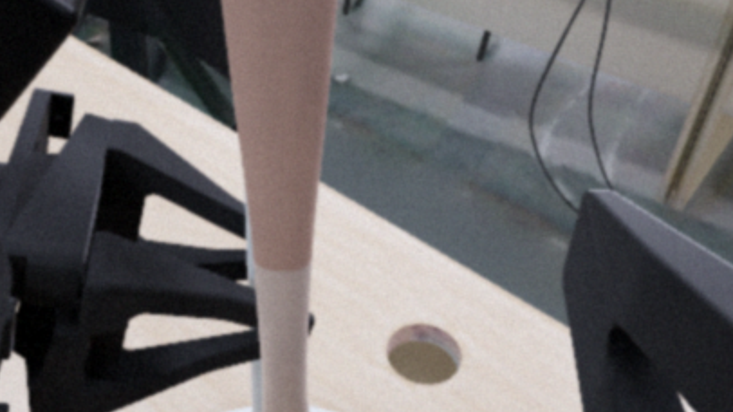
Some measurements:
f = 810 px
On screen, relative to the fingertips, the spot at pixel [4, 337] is lower.
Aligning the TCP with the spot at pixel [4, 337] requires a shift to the left.
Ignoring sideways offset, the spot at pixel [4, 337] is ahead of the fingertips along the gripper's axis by 6.7 cm.
